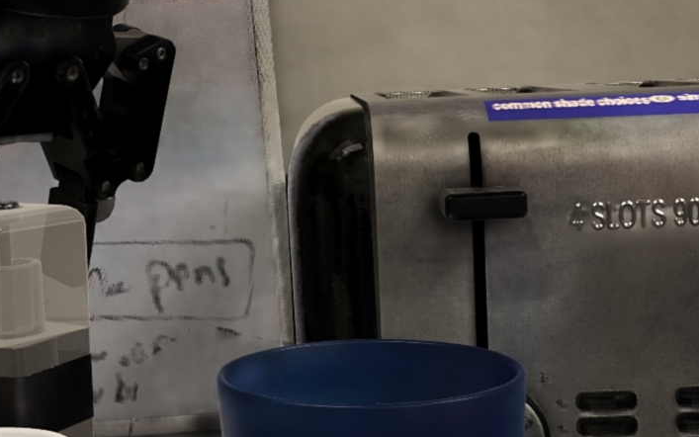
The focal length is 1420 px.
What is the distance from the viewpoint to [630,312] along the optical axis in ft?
1.89

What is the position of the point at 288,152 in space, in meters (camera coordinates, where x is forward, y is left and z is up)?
(0.910, 0.039, 0.042)

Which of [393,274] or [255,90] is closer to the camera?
[393,274]

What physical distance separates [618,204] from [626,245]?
0.02 m

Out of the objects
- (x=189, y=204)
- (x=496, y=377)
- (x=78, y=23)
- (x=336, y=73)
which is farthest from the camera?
(x=336, y=73)

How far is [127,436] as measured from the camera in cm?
78.9

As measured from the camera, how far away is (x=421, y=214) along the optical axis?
570mm

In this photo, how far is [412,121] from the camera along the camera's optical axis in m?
0.58

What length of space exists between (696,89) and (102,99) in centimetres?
24.7

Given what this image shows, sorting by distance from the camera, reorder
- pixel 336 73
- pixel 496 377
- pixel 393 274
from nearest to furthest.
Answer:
pixel 496 377
pixel 393 274
pixel 336 73

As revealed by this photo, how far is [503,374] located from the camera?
0.41m

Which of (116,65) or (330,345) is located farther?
(116,65)

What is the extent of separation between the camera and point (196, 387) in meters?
0.81

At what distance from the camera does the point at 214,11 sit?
0.85 metres

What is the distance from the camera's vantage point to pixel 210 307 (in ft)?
2.67

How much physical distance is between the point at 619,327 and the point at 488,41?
1.250 feet

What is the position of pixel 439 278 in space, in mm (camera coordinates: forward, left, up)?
(573, -36, -24)

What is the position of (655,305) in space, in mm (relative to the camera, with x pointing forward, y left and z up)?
(577, -123, -35)

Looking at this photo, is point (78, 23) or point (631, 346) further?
point (631, 346)

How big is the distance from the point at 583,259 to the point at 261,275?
0.29 m

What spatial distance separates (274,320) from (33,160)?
16.7 cm

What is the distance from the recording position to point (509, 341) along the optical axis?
57.6 cm

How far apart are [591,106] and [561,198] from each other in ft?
0.14
